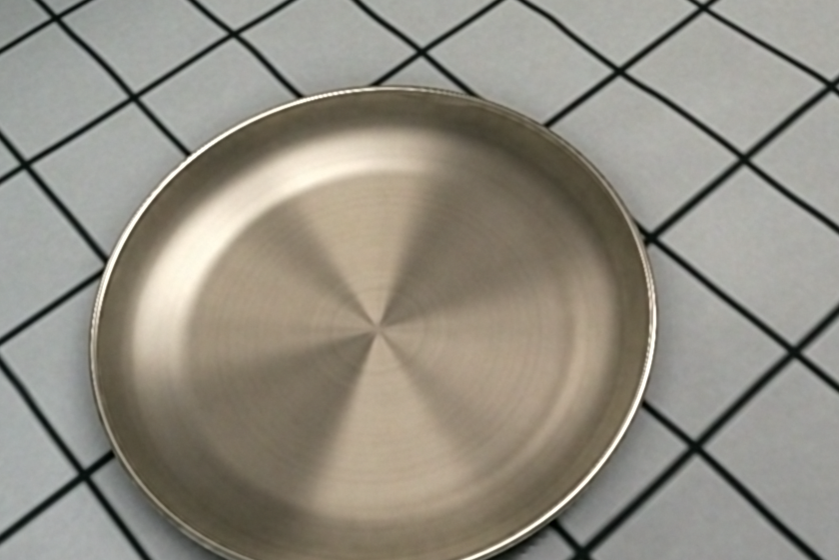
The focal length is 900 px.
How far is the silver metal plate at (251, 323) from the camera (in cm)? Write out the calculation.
Physical size ≈ 13.7 cm
Opposite edges: (102, 426), (645, 245)
Apparent size = √((645 − 102)² + (426 − 245)²) = 572 px
Depth = focal length × physical size / apparent size = 900 × 13.7 / 572 = 21.6 cm
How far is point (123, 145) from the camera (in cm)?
26.4
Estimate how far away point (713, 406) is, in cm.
21.7
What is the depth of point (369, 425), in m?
0.219
